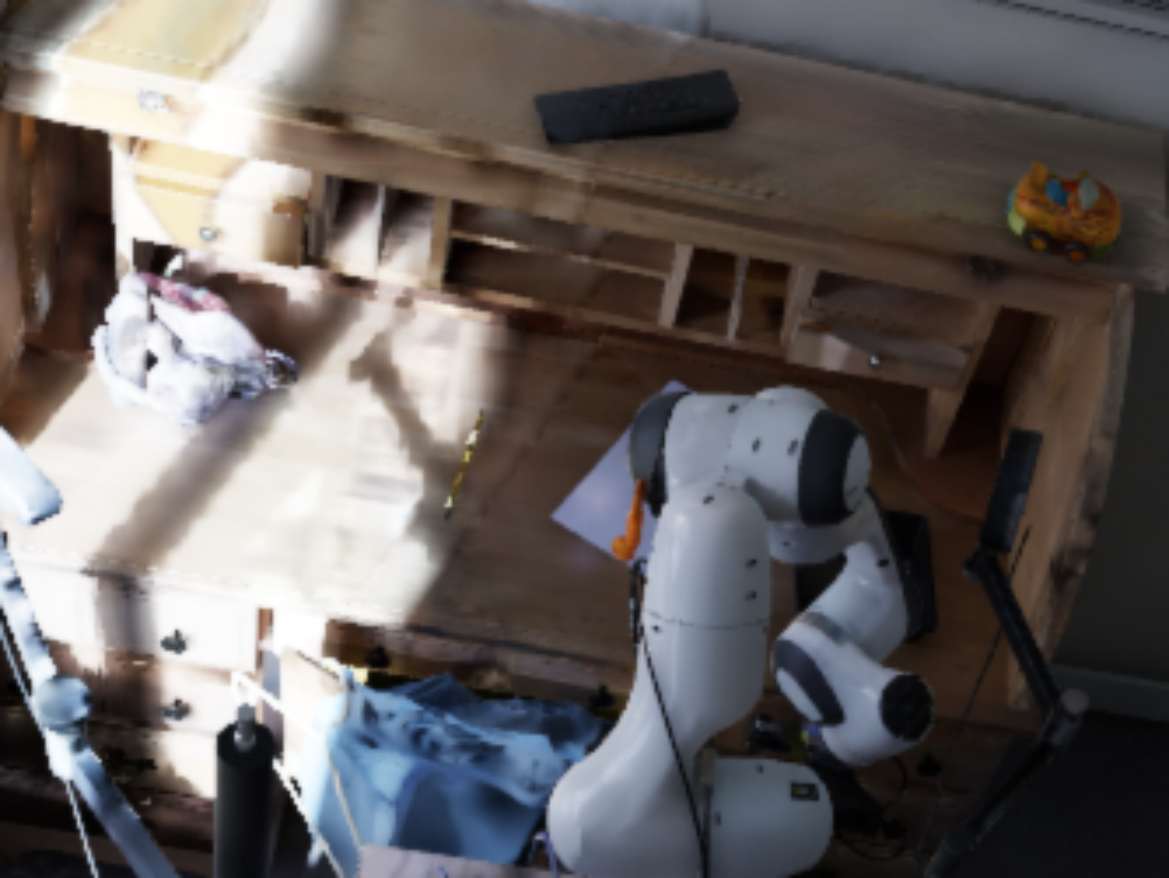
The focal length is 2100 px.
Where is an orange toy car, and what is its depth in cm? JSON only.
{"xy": [1062, 204], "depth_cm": 225.8}
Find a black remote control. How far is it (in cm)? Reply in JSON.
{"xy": [635, 103], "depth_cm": 224.5}
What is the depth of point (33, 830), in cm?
283.7
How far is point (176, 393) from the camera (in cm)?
237.4
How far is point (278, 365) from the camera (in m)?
2.441
